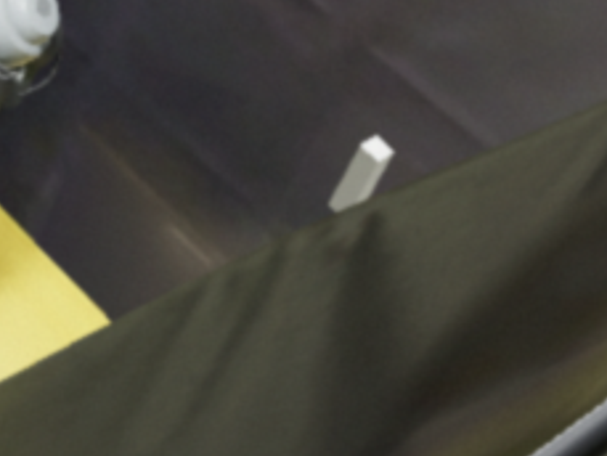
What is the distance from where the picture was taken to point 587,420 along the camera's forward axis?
1213 millimetres

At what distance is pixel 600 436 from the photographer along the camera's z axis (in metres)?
1.206

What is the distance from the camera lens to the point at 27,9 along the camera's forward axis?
234.6 centimetres

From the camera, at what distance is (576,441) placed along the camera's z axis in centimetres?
119.8
